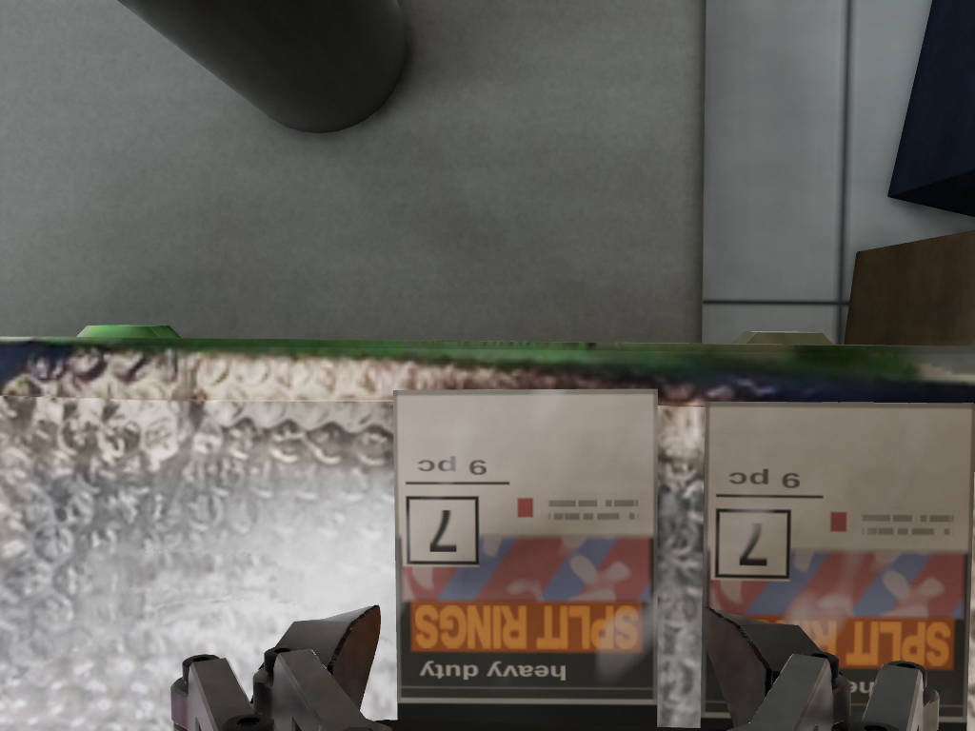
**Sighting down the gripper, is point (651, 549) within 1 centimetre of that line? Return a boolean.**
False

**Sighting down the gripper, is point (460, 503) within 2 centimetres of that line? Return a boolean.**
False

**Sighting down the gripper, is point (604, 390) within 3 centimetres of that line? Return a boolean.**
False

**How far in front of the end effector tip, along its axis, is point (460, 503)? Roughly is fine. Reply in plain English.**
About 2 centimetres, forward only.

